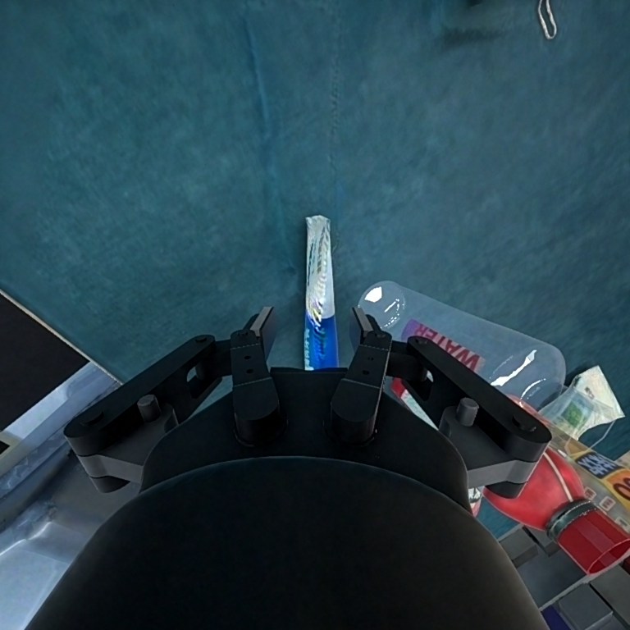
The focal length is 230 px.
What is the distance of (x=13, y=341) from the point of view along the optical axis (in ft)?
0.825

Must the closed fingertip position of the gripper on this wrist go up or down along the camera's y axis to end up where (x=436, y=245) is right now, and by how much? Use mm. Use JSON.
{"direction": "up", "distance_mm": 79}

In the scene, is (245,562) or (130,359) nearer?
(245,562)

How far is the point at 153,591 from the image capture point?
20 millimetres

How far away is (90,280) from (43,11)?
6.18 inches

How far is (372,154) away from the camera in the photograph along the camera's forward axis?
0.646ft

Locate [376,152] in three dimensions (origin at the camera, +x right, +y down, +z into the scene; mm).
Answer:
(53, -141, 197)

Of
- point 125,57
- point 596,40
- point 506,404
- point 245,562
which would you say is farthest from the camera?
point 596,40

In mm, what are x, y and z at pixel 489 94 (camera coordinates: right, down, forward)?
(155, -196, 202)

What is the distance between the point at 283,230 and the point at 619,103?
1.218 ft

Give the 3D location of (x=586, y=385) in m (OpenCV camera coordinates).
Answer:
(0.443, 0.116, 0.371)

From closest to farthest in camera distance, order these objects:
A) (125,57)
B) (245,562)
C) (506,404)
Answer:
(245,562)
(506,404)
(125,57)

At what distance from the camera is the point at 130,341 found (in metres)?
0.204

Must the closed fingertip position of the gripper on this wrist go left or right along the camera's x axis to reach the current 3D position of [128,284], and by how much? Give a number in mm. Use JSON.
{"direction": "left", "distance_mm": 153}

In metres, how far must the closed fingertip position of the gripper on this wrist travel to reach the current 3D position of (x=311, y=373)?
0.071

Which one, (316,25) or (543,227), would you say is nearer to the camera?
(316,25)

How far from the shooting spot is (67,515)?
0.238 meters

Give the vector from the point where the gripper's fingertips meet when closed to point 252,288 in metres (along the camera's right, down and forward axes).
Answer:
(-0.057, -0.030, 0.057)

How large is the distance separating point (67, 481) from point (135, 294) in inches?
9.73

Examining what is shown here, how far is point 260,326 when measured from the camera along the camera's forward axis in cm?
12.5

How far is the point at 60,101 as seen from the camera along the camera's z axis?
0.145 metres

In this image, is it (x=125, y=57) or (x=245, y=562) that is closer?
(x=245, y=562)

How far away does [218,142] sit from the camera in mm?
170

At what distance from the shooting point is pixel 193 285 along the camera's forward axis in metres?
0.200

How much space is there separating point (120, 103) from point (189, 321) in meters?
0.158

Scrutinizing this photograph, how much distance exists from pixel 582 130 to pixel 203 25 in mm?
358

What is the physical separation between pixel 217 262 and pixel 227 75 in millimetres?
130
